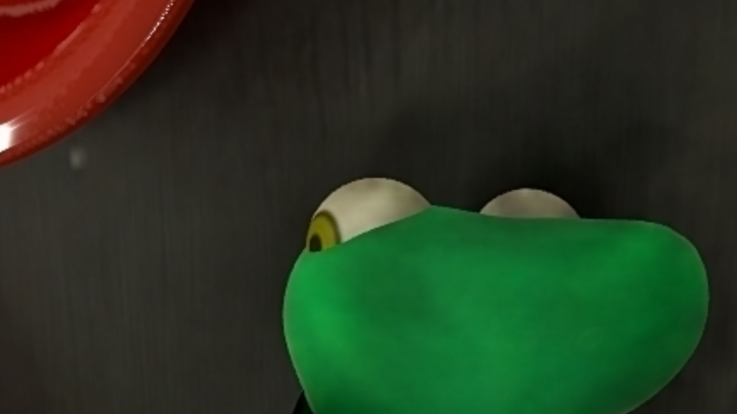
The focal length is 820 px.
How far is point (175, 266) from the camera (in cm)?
22.3
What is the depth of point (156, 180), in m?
0.219
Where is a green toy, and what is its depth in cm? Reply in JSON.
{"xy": [503, 341], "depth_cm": 12.0}
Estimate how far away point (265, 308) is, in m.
0.222
